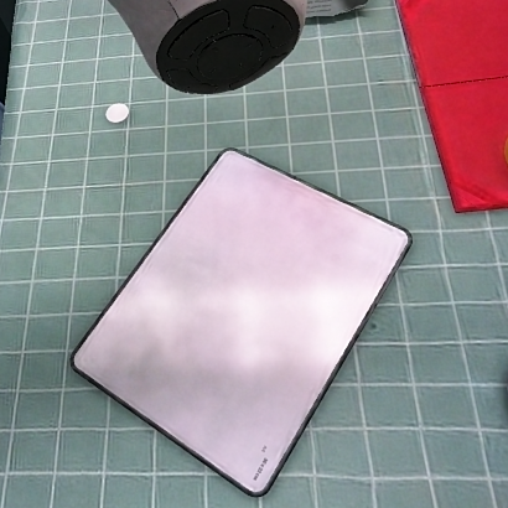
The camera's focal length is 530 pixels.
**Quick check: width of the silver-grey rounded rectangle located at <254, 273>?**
227 mm

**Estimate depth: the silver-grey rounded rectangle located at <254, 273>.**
536 mm

